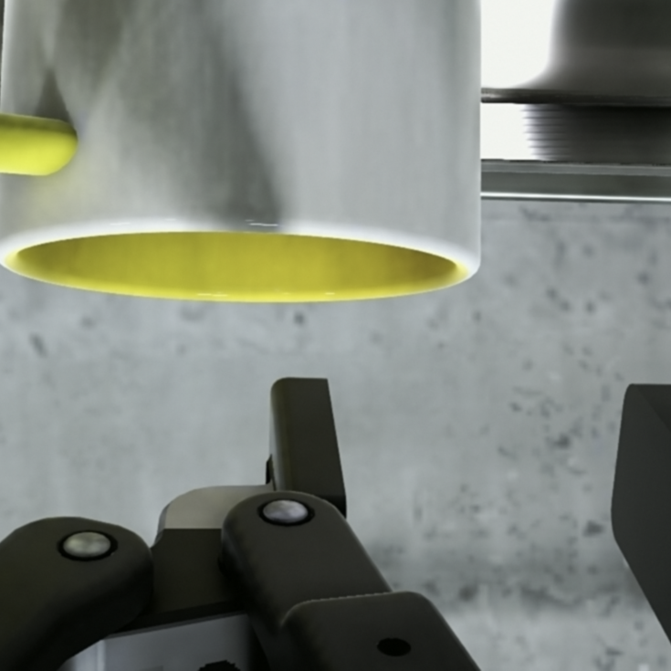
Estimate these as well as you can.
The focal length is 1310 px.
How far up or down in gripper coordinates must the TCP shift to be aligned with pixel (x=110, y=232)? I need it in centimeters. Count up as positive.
2.2
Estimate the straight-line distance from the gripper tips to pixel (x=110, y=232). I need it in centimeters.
6.0
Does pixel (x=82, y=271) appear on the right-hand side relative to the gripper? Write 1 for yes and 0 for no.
0
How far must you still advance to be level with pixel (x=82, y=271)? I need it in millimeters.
80
